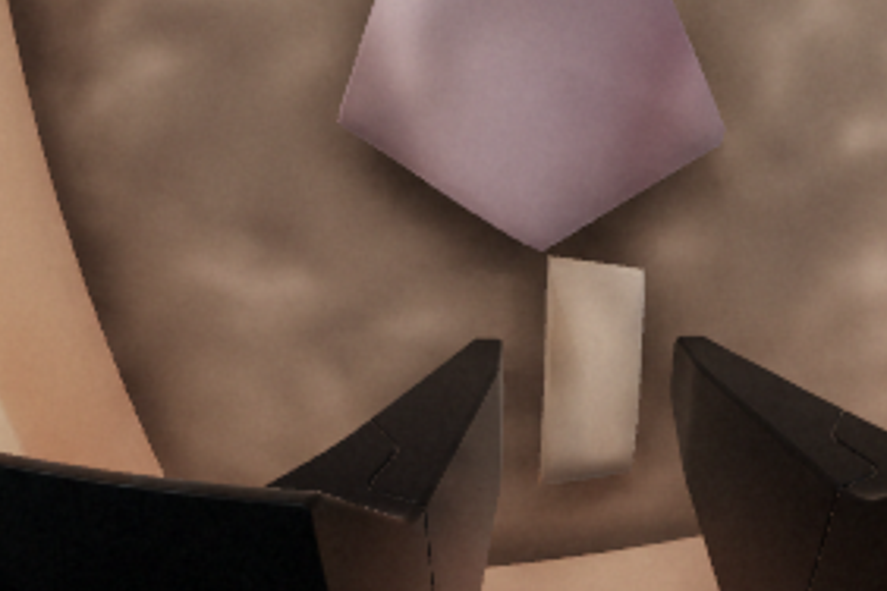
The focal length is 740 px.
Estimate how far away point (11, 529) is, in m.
0.04
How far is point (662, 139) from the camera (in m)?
0.09
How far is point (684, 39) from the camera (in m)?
0.09
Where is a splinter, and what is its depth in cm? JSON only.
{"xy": [592, 341], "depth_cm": 10.3}
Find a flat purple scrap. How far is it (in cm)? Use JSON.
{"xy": [479, 89], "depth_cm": 9.0}
